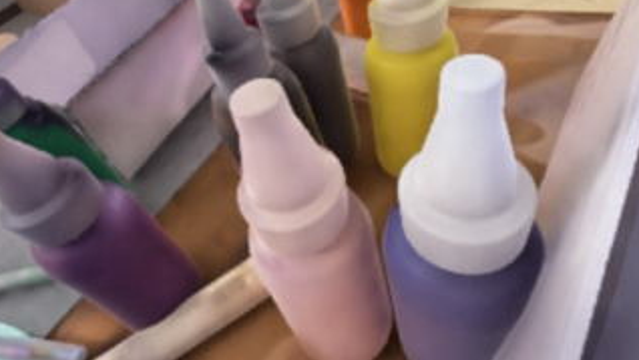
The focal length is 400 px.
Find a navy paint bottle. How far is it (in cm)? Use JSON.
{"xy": [433, 326], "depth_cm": 8.4}
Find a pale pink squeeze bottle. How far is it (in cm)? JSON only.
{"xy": [308, 294], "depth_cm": 9.2}
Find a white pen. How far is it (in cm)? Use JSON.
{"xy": [15, 352], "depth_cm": 15.2}
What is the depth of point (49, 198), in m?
0.105
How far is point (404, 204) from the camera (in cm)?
7.2
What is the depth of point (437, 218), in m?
0.068
